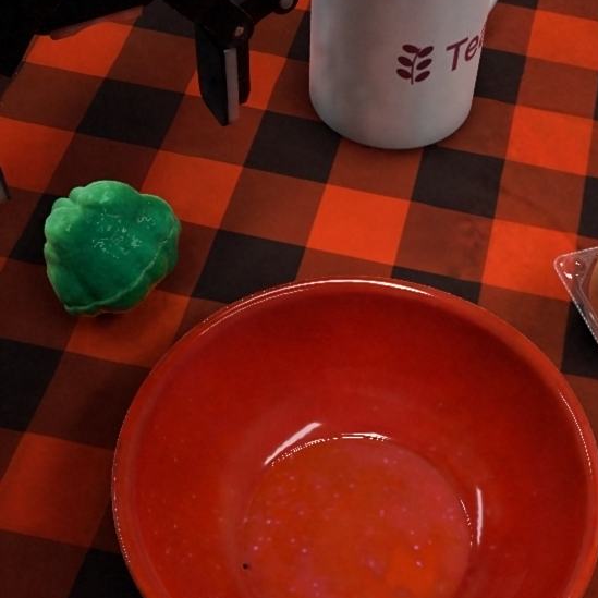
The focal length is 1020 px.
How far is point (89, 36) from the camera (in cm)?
52.2
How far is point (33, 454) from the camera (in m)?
0.392
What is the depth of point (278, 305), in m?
0.377
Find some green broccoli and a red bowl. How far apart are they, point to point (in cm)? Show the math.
Green broccoli: pixel (138, 240), depth ≈ 39.8 cm
Red bowl: pixel (339, 479), depth ≈ 39.8 cm
Offset across the image ≈ 12.1 cm
Depth offset = 39.8 - 39.8 = 0.0 cm
Total distance = sqrt(offset across the image^2 + depth offset^2) = sqrt(12.1^2 + 0.0^2) = 12.1 cm
